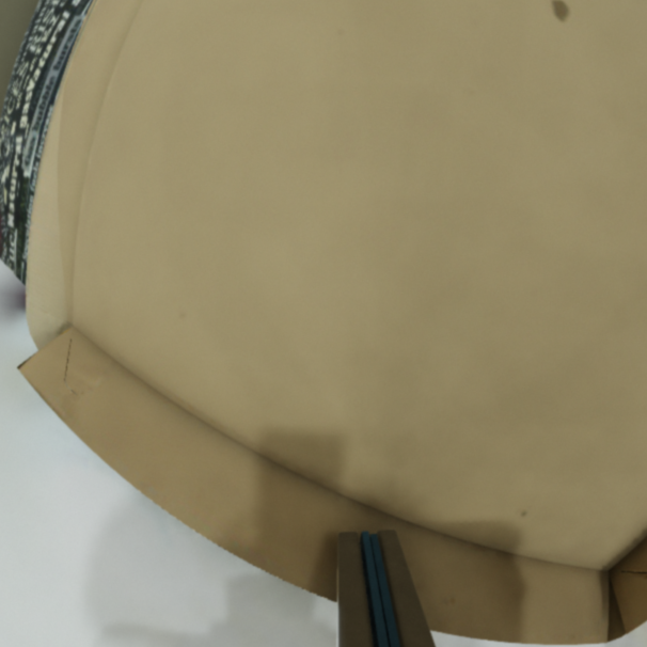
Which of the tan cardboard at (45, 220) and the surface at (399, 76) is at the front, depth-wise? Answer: I'd say the surface at (399, 76).
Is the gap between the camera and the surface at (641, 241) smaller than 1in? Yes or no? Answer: no
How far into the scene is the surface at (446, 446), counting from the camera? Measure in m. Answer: It's roughly 0.096m from the lens.
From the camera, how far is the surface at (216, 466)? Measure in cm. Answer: Around 11.2cm.
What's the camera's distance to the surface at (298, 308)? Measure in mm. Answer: The camera is 98mm from the surface at (298, 308).
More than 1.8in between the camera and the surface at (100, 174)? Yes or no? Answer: yes
